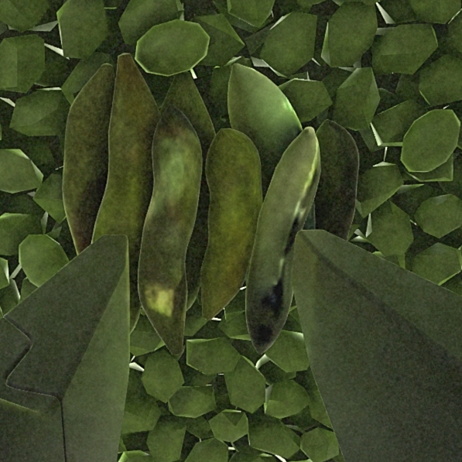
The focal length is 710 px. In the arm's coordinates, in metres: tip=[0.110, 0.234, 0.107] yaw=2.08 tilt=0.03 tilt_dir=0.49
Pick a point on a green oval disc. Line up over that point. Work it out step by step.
Green oval disc: pixel (181, 41)
Where the gripper would land: (200, 208)
Offset right in the image ≈ -0.003 m
Offset up in the image ≈ 0.030 m
Image right, in the arm's axes = (cos(yaw), sin(yaw)) = (cos(2.08), sin(2.08)) = (-0.487, 0.873)
Image up, in the arm's axes = (-sin(yaw), cos(yaw)) = (-0.873, -0.487)
Move = offset right × image right + offset up × image up = -0.003 × (-0.487, 0.873) + 0.030 × (-0.873, -0.487) = (-0.025, -0.017) m
Target = tip + move = (0.110, 0.234) + (-0.025, -0.017) = (0.085, 0.217) m
Distance to move = √((-0.025)² + (-0.017)²) = 0.030 m
Already lined up (within 0.02 m)? 0.030 ≥ 0.02, so no
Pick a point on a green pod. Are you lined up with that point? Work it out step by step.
Green pod: pixel (169, 300)
Where the gripper would land: (200, 208)
Offset right in the image ≈ -0.006 m
Offset up in the image ≈ -0.014 m
Image right, in the arm's axes = (cos(yaw), sin(yaw)) = (cos(2.08), sin(2.08)) = (-0.487, 0.873)
Image up, in the arm's axes = (-sin(yaw), cos(yaw)) = (-0.873, -0.487)
Move = offset right × image right + offset up × image up = -0.006 × (-0.487, 0.873) + (-0.014) × (-0.873, -0.487) = (0.015, 0.002) m
Target = tip + move = (0.110, 0.234) + (0.015, 0.002) = (0.125, 0.236) m
Distance to move = √(0.015² + 0.002²) = 0.015 m
Lined up (within 0.02 m)? 0.015 < 0.02, so yes
